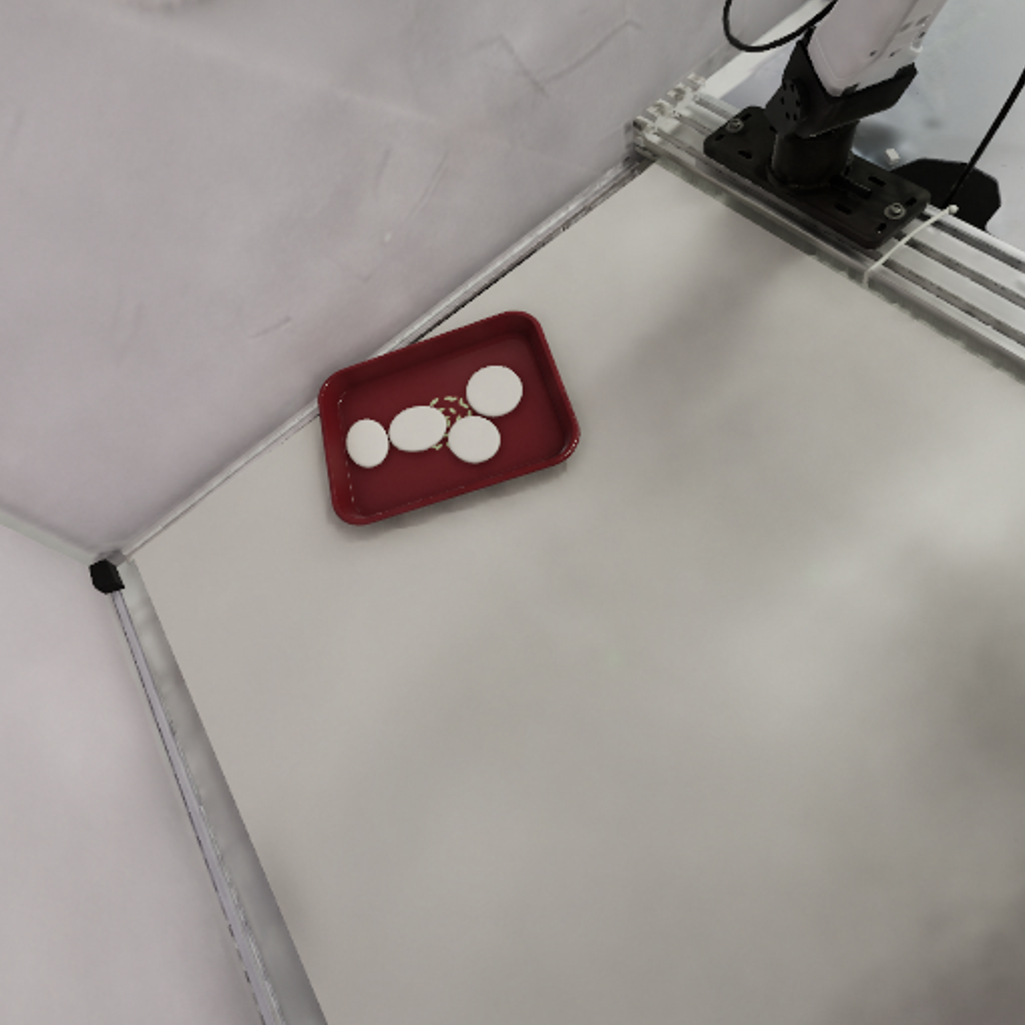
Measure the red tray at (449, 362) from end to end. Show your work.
Physical size ≈ 23.8 cm
Edge pixels: (325, 456), (560, 378)
Size in pixels = sqrt((560 - 325)^2 + (456 - 378)^2) = 248 px
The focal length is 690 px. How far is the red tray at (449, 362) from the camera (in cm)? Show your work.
Depth = focal length * physical size / size in pixels = 690 * 23.8 / 248 = 66.2 cm
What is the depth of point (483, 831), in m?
0.508
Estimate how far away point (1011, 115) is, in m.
0.654
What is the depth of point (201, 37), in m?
0.469
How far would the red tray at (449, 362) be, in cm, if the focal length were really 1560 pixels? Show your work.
Depth = focal length * physical size / size in pixels = 1560 * 23.8 / 248 = 149.7 cm
